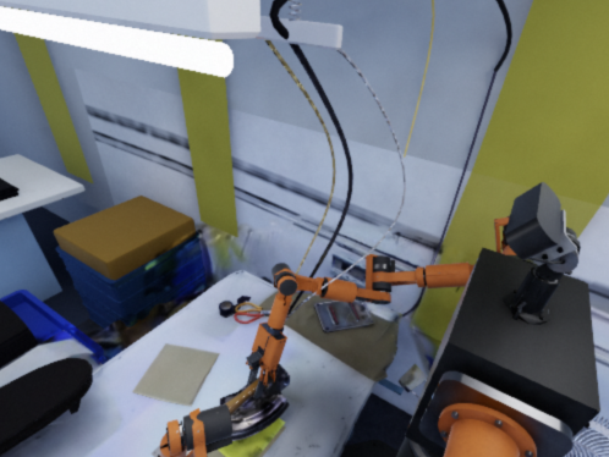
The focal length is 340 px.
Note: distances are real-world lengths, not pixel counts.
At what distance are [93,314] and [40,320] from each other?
0.94 meters

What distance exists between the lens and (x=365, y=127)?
126.4 cm

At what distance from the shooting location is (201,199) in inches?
78.54

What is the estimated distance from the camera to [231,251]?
204.8 cm

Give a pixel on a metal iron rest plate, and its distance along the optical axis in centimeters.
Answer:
(332, 312), 133.7 centimeters

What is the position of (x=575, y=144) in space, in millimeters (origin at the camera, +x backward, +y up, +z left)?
(-926, 233, -765)

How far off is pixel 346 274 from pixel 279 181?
54.6cm

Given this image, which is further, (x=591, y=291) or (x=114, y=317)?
(x=114, y=317)

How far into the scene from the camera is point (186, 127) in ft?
5.90

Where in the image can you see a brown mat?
[356, 350]

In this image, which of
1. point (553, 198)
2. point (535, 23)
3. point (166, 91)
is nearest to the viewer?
point (553, 198)

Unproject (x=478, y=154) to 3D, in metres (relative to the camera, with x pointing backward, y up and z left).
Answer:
(-1.078, 0.236, -0.566)

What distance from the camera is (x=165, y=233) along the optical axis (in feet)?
6.34

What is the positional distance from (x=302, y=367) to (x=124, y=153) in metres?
1.86

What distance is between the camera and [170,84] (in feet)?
5.74

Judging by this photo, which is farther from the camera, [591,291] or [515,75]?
[591,291]

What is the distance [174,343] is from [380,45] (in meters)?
1.23

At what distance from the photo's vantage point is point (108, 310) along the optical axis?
1951mm

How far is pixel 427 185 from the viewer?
121.6 cm
